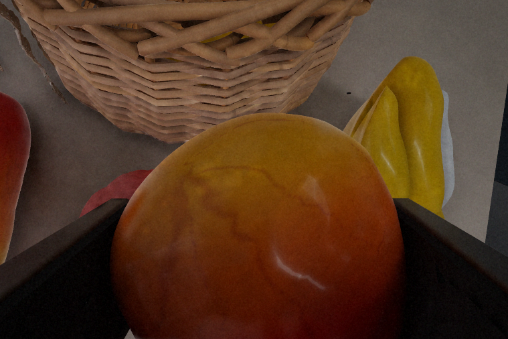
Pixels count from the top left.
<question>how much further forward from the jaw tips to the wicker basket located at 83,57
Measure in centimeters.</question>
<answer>6.3</answer>
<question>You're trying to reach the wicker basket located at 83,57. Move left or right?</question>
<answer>left</answer>
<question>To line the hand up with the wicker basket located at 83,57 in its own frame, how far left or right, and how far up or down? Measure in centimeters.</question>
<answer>left: 6.6, up: 4.9</answer>
